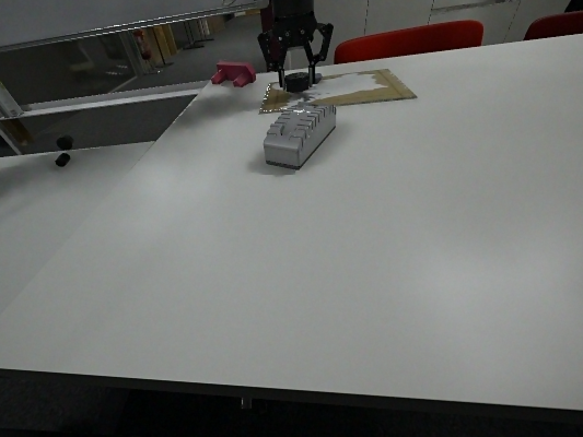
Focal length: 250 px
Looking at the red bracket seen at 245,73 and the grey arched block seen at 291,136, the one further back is the red bracket.
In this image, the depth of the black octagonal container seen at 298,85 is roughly 51.9 cm.
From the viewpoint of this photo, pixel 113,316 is 19.5 cm away.
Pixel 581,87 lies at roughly 45.6 cm from the camera.
